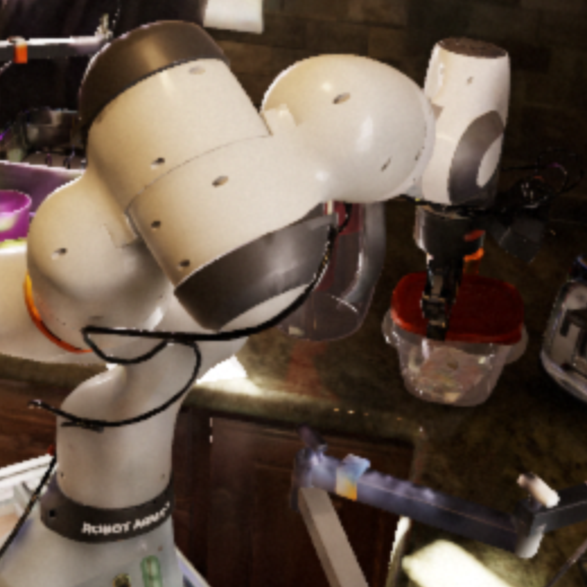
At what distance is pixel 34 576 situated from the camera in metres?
1.198

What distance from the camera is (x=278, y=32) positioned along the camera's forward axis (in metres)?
1.952

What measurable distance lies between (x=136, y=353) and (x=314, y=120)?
361 mm

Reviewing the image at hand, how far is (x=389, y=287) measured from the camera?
177.1 centimetres

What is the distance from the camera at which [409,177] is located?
93.6cm

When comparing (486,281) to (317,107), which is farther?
(486,281)

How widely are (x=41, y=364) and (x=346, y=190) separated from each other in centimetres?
77.9

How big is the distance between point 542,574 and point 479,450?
21.5cm

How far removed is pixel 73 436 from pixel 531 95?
1.044m

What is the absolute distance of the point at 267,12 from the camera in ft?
6.366

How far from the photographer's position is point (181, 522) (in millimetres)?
1648

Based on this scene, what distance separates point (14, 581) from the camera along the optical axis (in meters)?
1.203

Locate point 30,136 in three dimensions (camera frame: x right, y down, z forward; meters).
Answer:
(-0.421, -0.252, 2.008)

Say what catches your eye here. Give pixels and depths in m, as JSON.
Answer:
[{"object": "red food storage lid", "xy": [500, 317], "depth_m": 1.455}]

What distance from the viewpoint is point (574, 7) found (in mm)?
1841

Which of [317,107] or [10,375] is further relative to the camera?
[10,375]

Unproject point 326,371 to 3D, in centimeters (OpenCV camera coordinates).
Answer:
(4.2, 9.9, 156.4)
